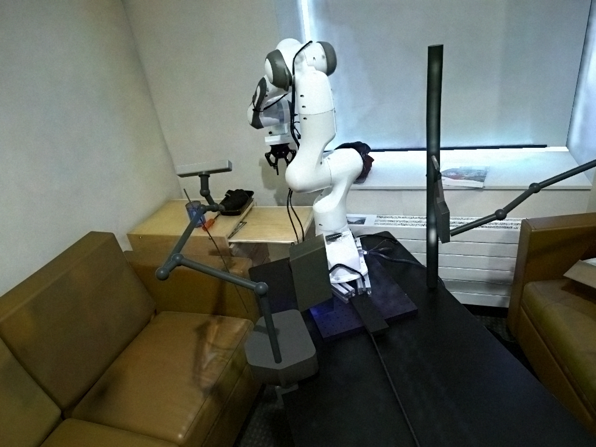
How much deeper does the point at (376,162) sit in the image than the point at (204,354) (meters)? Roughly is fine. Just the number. 0.7
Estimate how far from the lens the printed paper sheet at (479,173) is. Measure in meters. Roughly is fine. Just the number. 1.9
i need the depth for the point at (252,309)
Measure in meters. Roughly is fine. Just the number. 1.8
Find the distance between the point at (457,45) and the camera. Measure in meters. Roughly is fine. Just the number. 1.9
